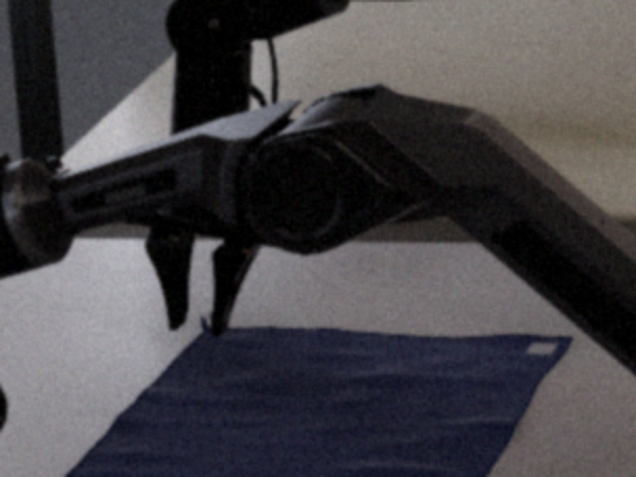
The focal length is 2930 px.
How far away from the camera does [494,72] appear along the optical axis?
9.657 feet

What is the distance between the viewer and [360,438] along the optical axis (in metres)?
1.977

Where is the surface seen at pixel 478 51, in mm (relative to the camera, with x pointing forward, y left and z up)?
(3034, -166, 195)

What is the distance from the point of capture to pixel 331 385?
207.8cm

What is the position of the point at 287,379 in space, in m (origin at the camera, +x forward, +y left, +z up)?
(2.096, 0.022, -0.101)

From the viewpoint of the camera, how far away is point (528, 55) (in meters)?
3.003

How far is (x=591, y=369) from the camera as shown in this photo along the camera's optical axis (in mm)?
2082

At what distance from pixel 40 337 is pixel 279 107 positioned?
75.6 centimetres

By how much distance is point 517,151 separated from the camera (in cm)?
144.7

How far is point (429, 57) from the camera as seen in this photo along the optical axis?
3.021 meters

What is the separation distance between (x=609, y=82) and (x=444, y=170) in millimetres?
1460

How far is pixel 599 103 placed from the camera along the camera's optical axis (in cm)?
279.8

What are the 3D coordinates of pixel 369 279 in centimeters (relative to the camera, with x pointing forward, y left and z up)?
(231.4, -4.1, -3.2)

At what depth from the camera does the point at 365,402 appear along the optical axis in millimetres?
2038

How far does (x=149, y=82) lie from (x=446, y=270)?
0.744m

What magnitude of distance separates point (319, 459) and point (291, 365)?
192 mm
